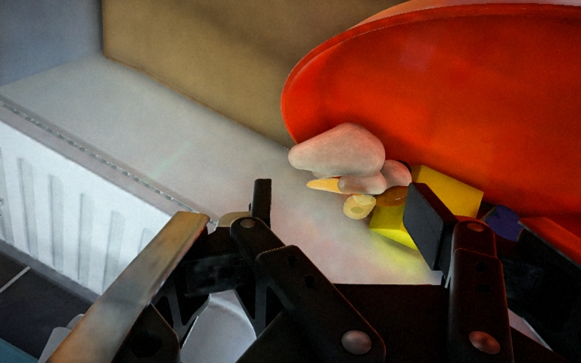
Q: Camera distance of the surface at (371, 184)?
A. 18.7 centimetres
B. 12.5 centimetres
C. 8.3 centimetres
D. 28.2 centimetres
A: A
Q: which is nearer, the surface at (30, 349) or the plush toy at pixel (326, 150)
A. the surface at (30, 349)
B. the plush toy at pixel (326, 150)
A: B
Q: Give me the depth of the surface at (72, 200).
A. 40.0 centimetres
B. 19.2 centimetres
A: B
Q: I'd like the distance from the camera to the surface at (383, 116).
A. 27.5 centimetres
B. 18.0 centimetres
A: B
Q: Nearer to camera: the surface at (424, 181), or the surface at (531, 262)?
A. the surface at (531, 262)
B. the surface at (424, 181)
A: A
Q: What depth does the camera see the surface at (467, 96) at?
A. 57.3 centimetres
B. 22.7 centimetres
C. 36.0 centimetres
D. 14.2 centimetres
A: D
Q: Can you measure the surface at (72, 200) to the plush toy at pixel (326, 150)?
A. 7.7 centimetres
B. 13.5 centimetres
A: B
